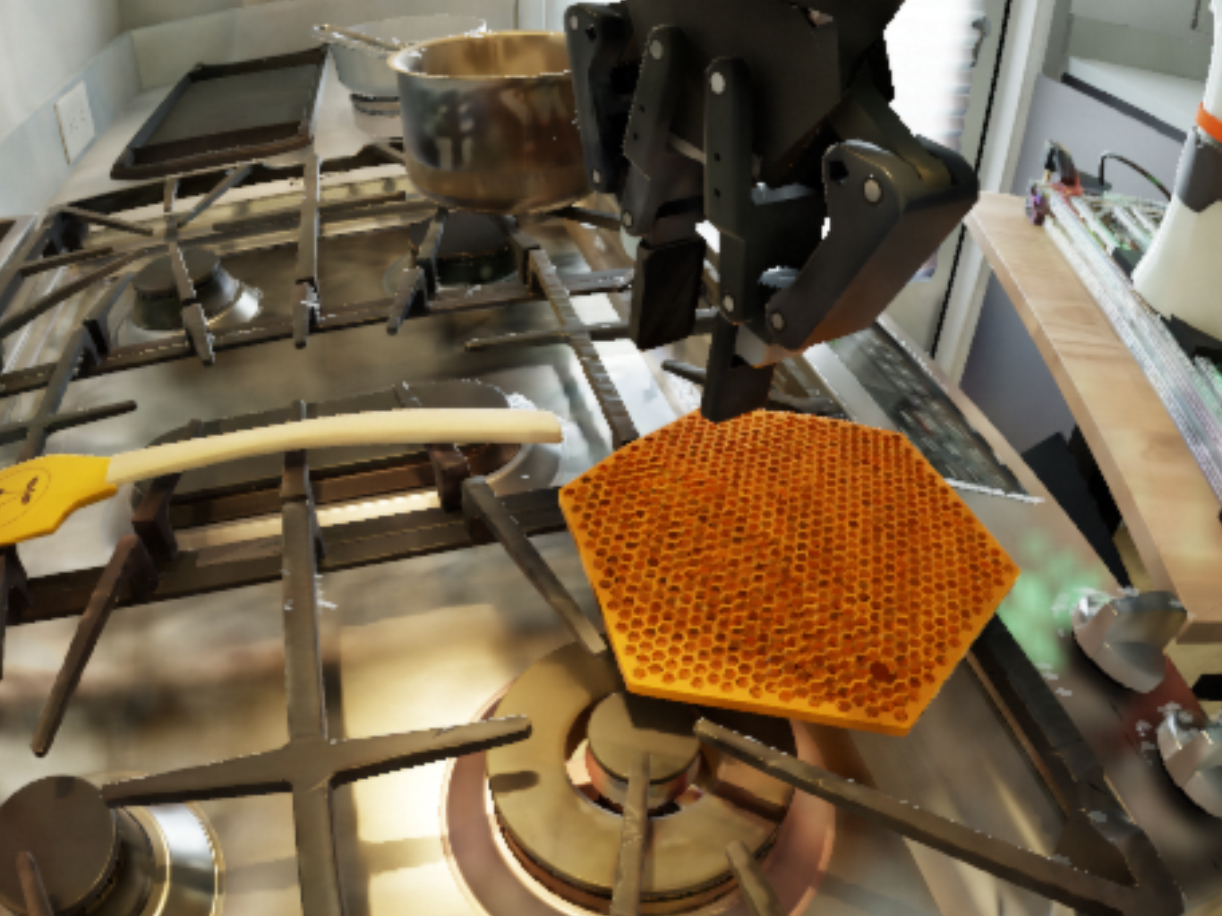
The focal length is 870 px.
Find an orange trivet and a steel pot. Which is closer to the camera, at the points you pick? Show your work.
Orange trivet: at (804, 549), depth ~ 33.7 cm
Steel pot: at (487, 92), depth ~ 51.0 cm
Compare the depths: 33.7 < 51.0
Closer: orange trivet
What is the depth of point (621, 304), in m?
0.643
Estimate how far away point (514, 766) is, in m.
0.308
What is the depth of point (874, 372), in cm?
51.3
